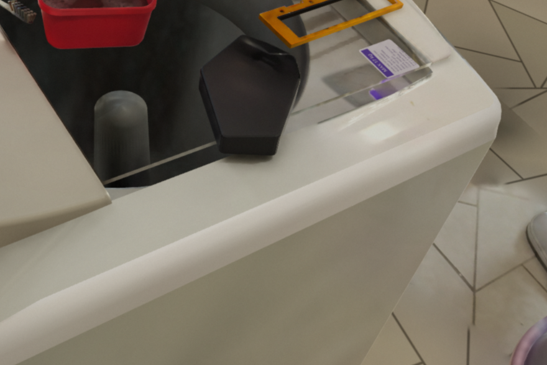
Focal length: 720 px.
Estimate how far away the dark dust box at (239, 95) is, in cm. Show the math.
True size ≈ 9.9 cm
Opposite edges: (198, 81), (290, 113)
Size in the image = √((290 − 198)² + (113 − 81)²) = 97 px
Distance from the camera = focal length × true size ÷ size in the image = 720 × 9.9 ÷ 97 = 73.5 cm
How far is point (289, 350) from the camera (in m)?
1.019
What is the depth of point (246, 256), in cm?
68.9
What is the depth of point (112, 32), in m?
0.739
